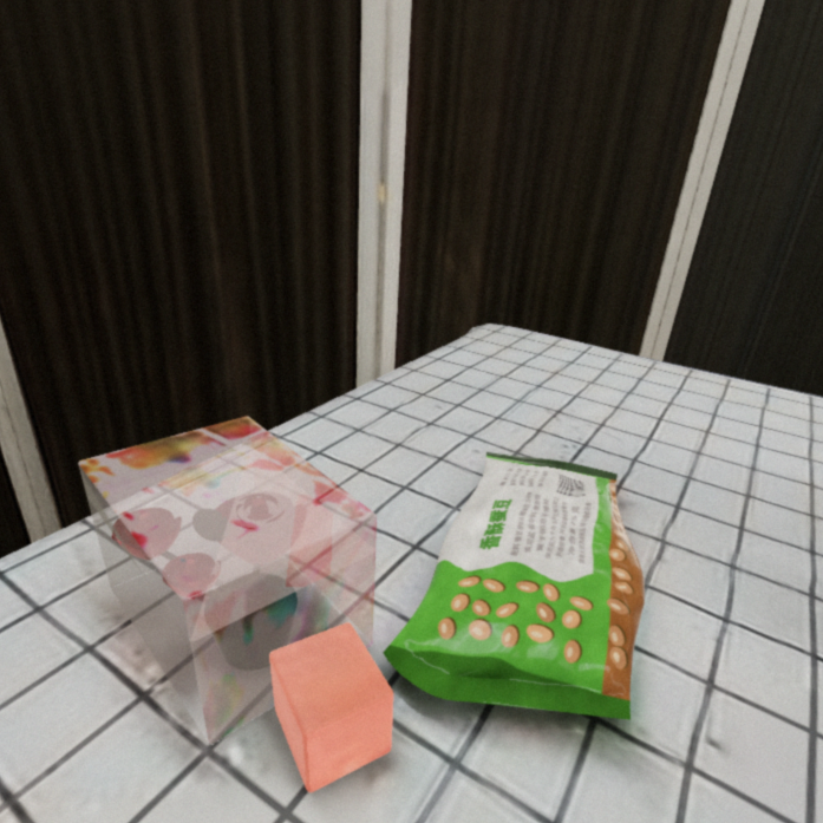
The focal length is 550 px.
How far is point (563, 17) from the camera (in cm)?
68.5
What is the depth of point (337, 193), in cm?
69.6
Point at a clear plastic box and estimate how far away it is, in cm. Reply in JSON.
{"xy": [222, 534], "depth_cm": 19.4}
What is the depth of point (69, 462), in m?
0.79
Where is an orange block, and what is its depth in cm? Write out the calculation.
Position in the image: (321, 713)
Edges: (309, 637), (360, 767)
Span in pixels = sqrt((360 - 309)^2 + (767 - 637)^2) = 140 px
Physical span: about 4.8 cm
Depth = focal length * physical span / span in pixels = 550 * 4.8 / 140 = 18.9 cm
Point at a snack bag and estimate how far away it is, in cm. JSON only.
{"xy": [557, 639], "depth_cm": 22.8}
